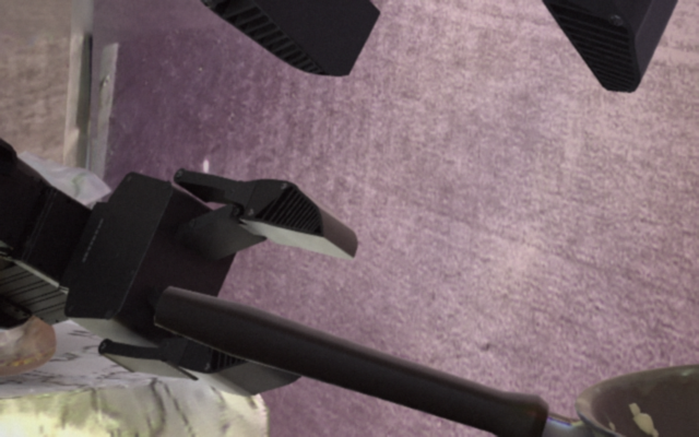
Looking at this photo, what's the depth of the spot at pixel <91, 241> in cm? 123.0 cm
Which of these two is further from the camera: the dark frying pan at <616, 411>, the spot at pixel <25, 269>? the spot at pixel <25, 269>
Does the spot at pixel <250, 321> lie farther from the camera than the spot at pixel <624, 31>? yes
